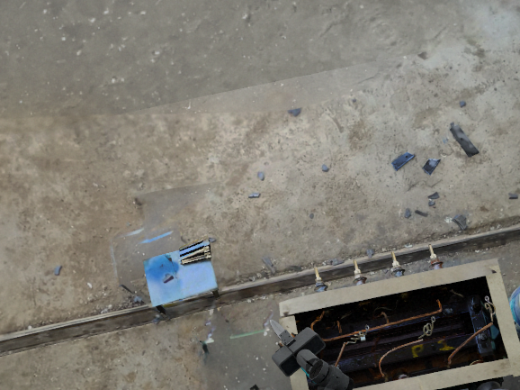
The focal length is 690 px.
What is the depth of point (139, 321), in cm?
274.6
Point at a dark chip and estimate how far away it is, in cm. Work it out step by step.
Position in the image: (467, 149)
Edge pixels: (452, 126), (473, 154)
Size in pixels = sqrt((473 - 452)^2 + (154 - 126)^2) = 35 px
True size: about 15.3 cm
Distance from the camera = focal length * true size / size in pixels = 690 * 15.3 / 35 = 301.6 cm
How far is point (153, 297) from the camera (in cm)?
257.8
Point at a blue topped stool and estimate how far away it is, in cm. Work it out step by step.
Position in the image: (177, 282)
Edge pixels: (149, 292), (214, 272)
Size in pixels = sqrt((214 - 149)^2 + (292 - 272)^2) = 68 px
True size: about 25.6 cm
Distance from the camera = focal length * true size / size in pixels = 690 * 25.6 / 68 = 259.8 cm
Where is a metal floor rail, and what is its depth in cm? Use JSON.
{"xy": [148, 317], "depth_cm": 275.0}
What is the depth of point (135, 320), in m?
2.748
